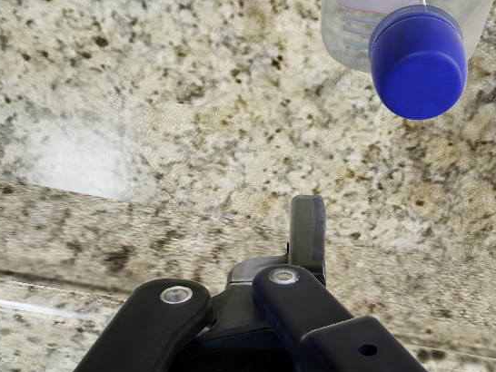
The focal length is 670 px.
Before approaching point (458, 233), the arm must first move 3.0 inches right and 6.3 inches down.
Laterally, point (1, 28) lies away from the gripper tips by 8.8 inches left.
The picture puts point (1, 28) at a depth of 15.8 inches.
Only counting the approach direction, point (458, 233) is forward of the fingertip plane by 12.3 inches.
